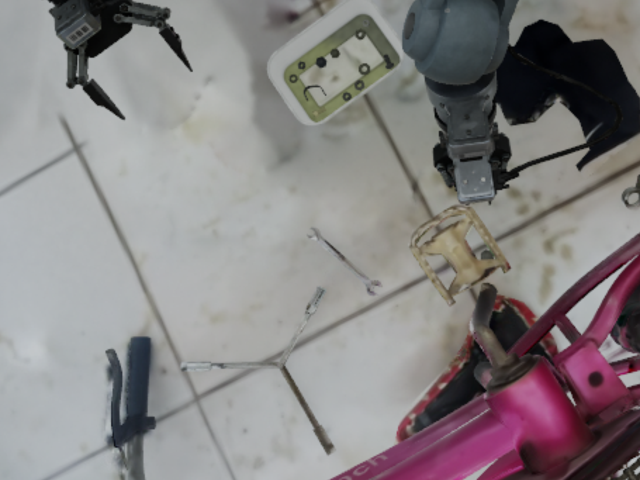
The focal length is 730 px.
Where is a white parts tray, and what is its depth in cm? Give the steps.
Pixel: (349, 20)
Edge pixels: (282, 99), (388, 22)
Size in the image = sqrt((388 - 282)**2 + (99 - 22)**2) = 131 px
Physical size ~ 18.7 cm
Depth = focal length * physical size / size in the image = 730 * 18.7 / 131 = 104.2 cm
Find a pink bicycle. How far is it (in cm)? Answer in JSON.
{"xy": [535, 458], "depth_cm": 54.3}
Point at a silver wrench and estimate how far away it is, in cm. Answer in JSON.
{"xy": [338, 256], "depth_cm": 106.7}
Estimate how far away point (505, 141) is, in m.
0.873
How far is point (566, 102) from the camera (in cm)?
102.6
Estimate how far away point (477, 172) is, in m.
0.826
